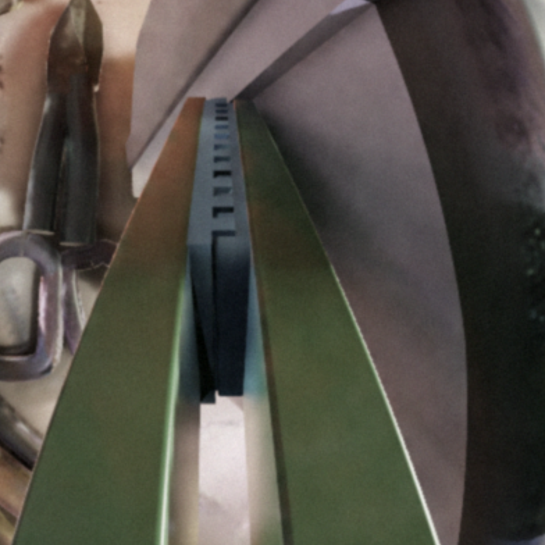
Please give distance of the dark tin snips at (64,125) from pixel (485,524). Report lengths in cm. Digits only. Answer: 21.1
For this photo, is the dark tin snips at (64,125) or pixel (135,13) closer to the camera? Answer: dark tin snips at (64,125)
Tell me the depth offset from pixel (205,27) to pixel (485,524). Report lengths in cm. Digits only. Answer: -2.1
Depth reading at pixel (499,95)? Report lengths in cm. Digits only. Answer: 3.2
